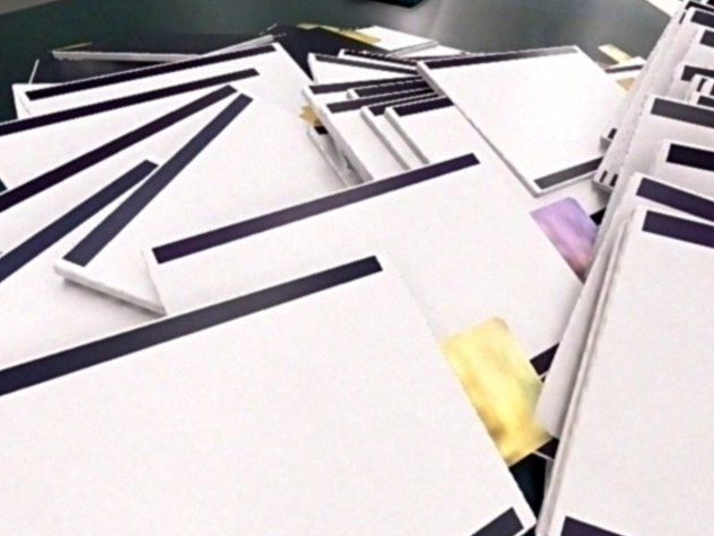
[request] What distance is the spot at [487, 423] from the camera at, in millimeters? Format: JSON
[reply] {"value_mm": 61}
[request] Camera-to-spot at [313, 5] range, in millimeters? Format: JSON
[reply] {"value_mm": 321}
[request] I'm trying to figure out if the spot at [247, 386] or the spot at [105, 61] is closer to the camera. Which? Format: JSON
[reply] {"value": "spot at [247, 386]"}
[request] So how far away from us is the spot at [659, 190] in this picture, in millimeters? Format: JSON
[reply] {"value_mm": 62}
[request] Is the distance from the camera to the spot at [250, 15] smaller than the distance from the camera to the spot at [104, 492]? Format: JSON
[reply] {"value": false}
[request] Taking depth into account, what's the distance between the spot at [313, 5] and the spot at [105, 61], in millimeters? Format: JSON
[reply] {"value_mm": 181}
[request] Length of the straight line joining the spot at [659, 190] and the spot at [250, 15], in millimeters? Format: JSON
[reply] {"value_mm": 278}
